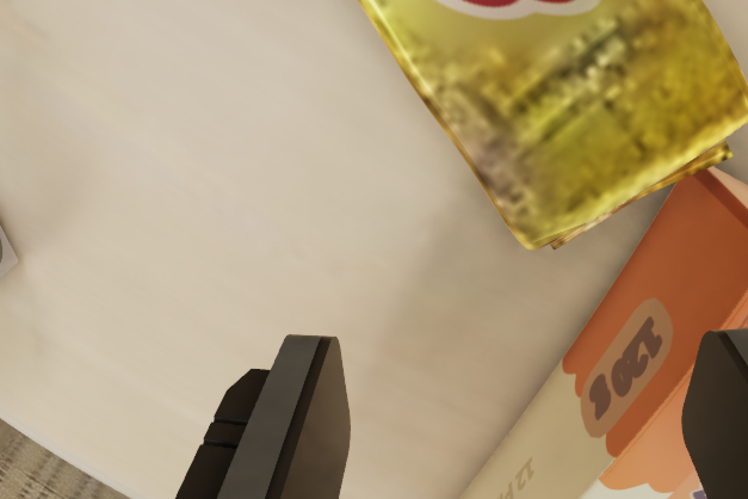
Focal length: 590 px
lateral/vertical alignment correction for the gold snack packet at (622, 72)
Report lengths in mm. Format: JSON Use signs: + is left and up.
Answer:
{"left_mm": -22, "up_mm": 38}
What's the vertical misalignment between the gripper heading and point (278, 91), seen in the wrist cam in mm? Format: JSON Positive means up.
Answer:
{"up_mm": 26}
What's the approach distance from the fingertips to the gold snack packet in mm? Format: JSON
Answer:
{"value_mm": 47}
What's the forward offset of point (278, 91) from the fingertips along the tool axis in mm? Format: JSON
Answer:
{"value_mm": 90}
How far left/right must the TCP travel to sit in line with point (286, 191) in mm? Format: JSON Use signs: + is left.
Answer:
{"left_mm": 60}
Tool tip moves 60 mm along its heading. Still short of point (286, 191) afterwards? Format: JSON
Answer:
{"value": true}
Horizontal alignment with point (278, 91) requires moving which way, left or right? Format: JSON
Answer:
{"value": "left"}
